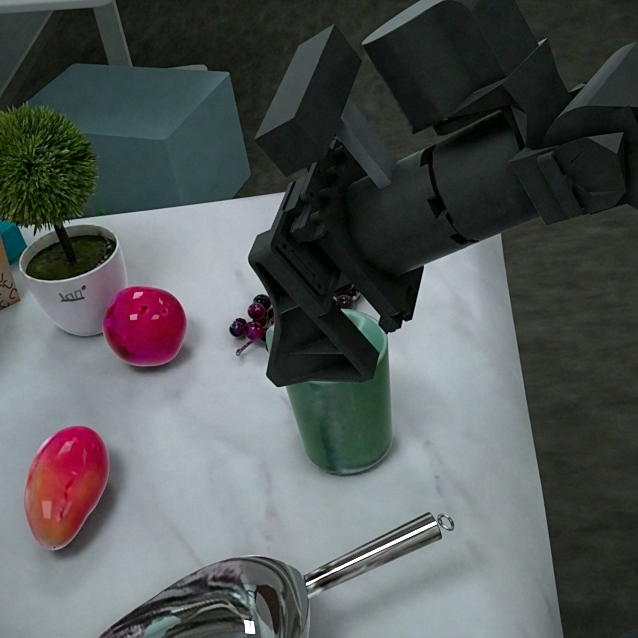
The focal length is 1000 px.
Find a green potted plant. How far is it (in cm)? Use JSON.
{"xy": [29, 144], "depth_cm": 87.6}
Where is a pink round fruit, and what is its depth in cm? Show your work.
Pixel: (160, 330)
Opposite edges: (102, 326), (186, 326)
Size in the image = 186 - 102 = 84 px
Actual size ≈ 7.8 cm
Depth = focal length × actual size / size in the image = 1000 × 7.8 / 84 = 92.9 cm
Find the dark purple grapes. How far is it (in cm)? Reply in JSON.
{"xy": [257, 332], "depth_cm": 94.0}
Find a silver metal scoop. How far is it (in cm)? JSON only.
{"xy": [251, 596], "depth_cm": 72.0}
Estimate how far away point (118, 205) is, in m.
2.425
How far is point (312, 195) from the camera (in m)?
0.526
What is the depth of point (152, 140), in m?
2.252
